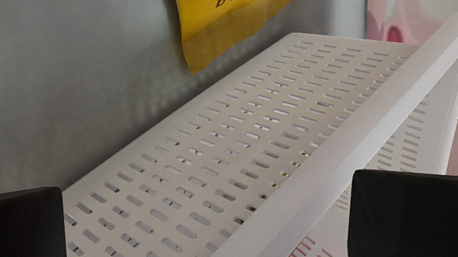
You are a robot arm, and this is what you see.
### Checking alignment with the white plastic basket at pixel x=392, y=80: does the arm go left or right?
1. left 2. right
2

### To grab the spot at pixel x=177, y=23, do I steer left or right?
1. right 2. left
2

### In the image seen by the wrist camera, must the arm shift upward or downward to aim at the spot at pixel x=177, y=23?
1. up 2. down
1

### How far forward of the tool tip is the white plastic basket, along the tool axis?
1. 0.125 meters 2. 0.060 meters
1

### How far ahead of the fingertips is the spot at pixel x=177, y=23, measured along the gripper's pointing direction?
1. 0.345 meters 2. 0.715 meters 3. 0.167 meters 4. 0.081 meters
3

